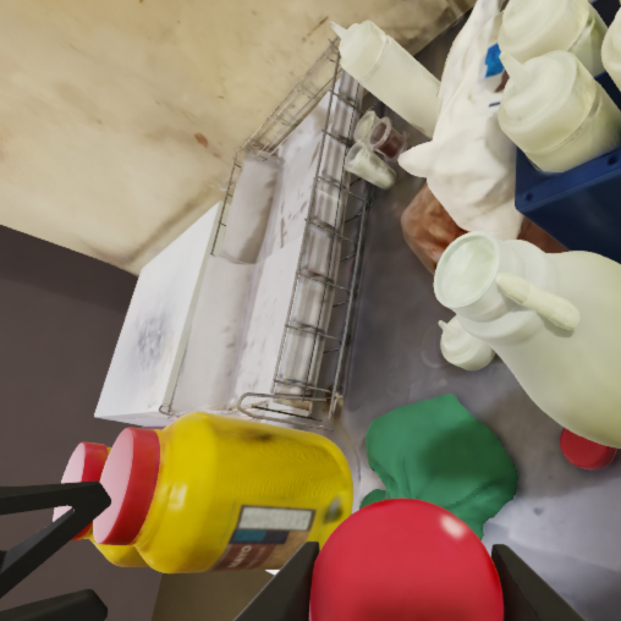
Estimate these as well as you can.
**Starting from the current fingertip position, how should the arm move in the gripper frame to reach the pale green bottle at [599, 362]?**
3.6 inches right, 0.1 inches up, 4.7 inches forward

**Say whether the yellow jar at [209, 514] is less than 10 inches from the pincer tips. Return a boolean.**
False

**Side of the white sauce bottle at [581, 119] with respect to the end effector: left or right?**
Right

